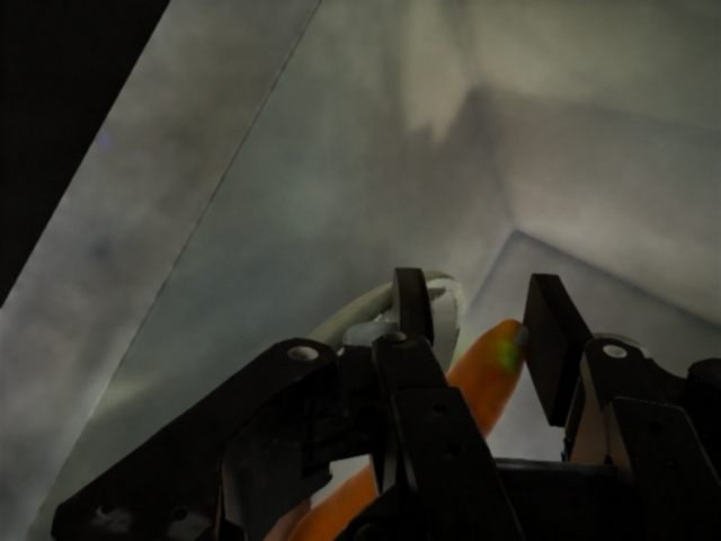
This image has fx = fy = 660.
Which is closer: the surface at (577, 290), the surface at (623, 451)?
surface at (623, 451)
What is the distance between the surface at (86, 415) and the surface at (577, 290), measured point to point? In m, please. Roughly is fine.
0.32
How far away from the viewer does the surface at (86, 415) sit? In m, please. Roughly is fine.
0.11
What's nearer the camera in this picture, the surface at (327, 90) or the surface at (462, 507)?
surface at (462, 507)
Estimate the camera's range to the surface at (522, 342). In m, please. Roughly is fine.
0.16
